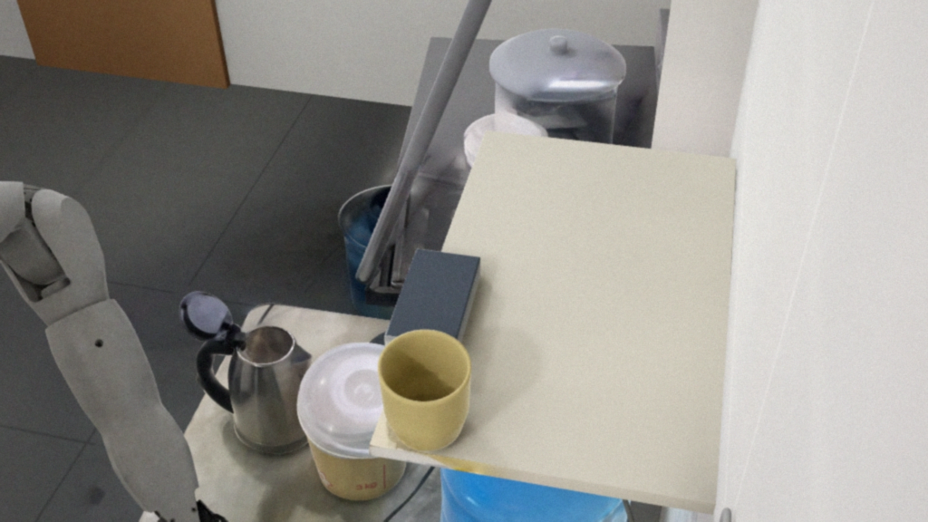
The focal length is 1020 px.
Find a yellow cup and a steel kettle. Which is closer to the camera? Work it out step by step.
Yellow cup: at (433, 401), depth ≈ 85.9 cm
Steel kettle: at (257, 369), depth ≈ 167.8 cm
Depths: 85.9 < 167.8
Answer: yellow cup
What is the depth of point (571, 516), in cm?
125.2
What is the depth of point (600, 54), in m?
2.25
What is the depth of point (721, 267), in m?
1.10
